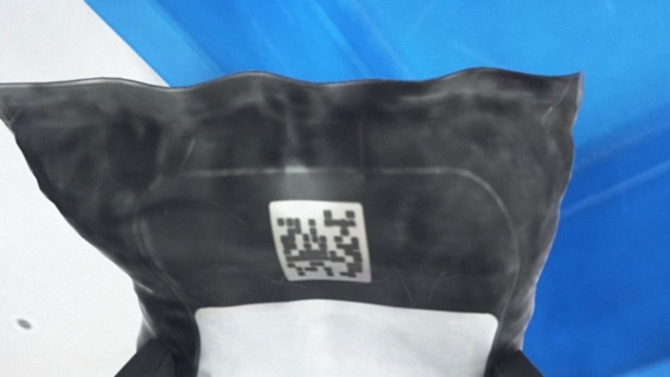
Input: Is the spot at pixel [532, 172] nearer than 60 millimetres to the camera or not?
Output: No
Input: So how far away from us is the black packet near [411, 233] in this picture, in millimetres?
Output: Roughly 93 millimetres.
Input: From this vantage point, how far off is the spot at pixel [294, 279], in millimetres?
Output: That's 99 millimetres.
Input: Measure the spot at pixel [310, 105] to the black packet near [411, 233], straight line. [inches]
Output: Looks like 0.9 inches.
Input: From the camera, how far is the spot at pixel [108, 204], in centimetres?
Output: About 9.6 centimetres.
